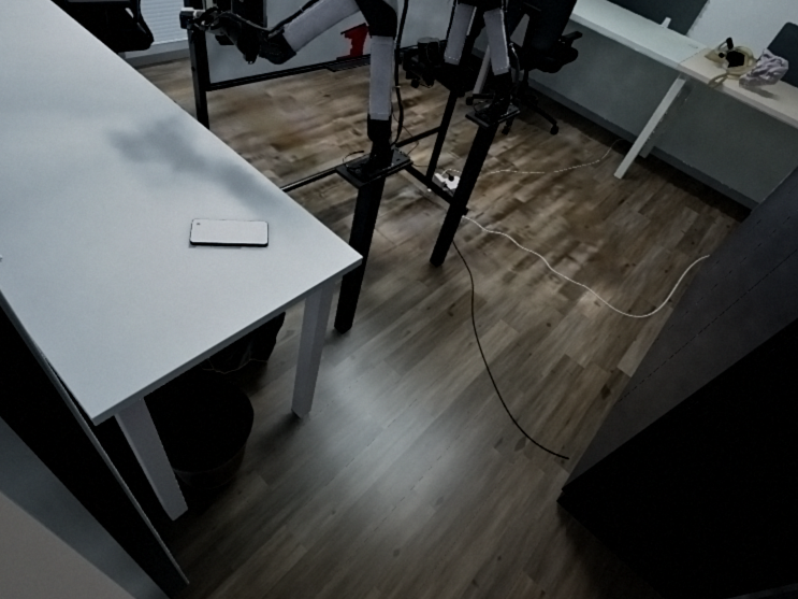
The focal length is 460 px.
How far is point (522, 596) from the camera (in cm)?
137.3
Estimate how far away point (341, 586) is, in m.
1.29
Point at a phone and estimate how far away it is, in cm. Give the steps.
Location: (213, 230)
Edges: (190, 232), (268, 233)
Size in pixels = sqrt((268 - 190)^2 + (233 - 232)^2) = 78 px
Physical size: about 16.1 cm
Distance = focal length * physical size / size in pixels = 460 * 16.1 / 78 = 94.9 cm
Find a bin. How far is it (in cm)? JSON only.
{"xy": [193, 448], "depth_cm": 144.2}
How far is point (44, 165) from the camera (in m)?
1.04
